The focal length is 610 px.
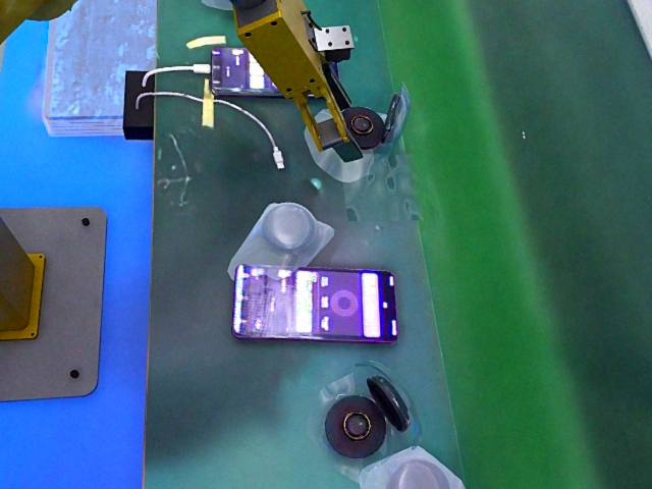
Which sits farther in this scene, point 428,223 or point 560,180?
point 560,180

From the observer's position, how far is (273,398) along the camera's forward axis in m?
0.581

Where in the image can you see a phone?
[357,320]

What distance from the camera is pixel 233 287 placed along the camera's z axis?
0.624m

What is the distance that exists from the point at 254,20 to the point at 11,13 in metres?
0.283

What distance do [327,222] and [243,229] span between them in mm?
91

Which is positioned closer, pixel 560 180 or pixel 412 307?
pixel 412 307

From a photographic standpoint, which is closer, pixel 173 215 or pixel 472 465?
pixel 472 465

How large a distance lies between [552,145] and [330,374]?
0.411 meters

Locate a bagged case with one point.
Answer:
(292, 249)

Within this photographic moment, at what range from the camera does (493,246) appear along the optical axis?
0.690 metres

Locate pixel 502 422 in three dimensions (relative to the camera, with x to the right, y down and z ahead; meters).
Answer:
(0.174, 0.175, 0.603)

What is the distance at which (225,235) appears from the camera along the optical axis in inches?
25.50

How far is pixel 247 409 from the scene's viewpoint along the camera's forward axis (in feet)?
1.882

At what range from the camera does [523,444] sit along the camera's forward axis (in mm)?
597

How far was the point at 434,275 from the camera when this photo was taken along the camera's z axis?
26.10 inches

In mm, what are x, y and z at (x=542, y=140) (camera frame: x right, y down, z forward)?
(271, -131, 768)

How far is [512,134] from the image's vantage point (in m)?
0.764

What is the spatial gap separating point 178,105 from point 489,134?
377 millimetres
